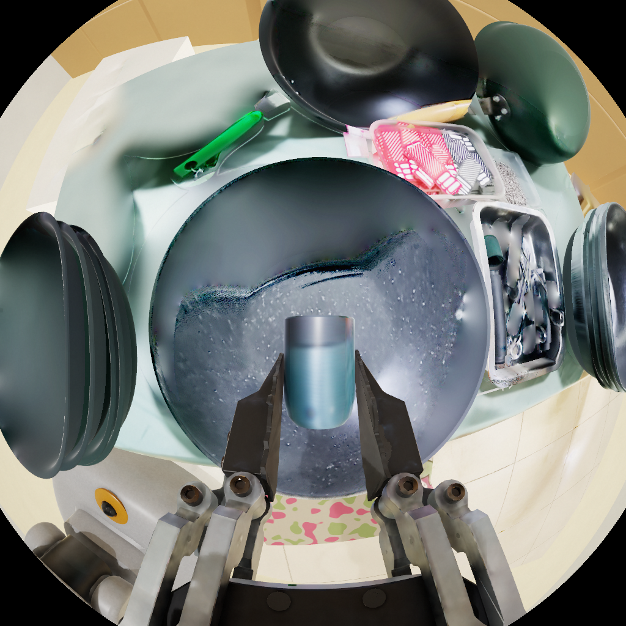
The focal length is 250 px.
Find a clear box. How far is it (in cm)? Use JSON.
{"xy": [444, 126], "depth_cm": 26.5}
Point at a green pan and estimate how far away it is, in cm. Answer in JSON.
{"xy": [526, 133], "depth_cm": 24.1}
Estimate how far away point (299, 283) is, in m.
0.291
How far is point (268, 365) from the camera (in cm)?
28.6
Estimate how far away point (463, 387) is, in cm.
22.0
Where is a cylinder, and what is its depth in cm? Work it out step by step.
Pixel: (316, 345)
Edges: (283, 372), (355, 372)
Apparent size = 355 - 283 = 72 px
Real size ≈ 2.8 cm
Distance = focal length × real size / apparent size = 250 × 2.8 / 72 = 9.7 cm
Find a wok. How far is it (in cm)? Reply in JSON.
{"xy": [120, 304], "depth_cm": 22.6}
